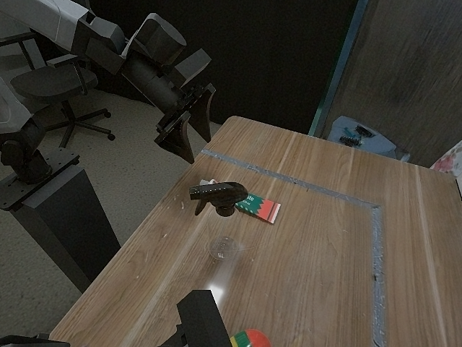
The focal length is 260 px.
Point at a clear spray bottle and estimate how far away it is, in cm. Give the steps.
Location: (223, 230)
Edge pixels: (207, 233), (240, 233)
Span in the image = 240 - 207 = 33 px
True span: about 5.6 cm
Depth = focal length * true span / span in the image = 260 * 5.6 / 33 = 44.1 cm
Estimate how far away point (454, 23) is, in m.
1.39
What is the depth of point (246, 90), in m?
2.04
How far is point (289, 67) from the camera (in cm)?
180.4
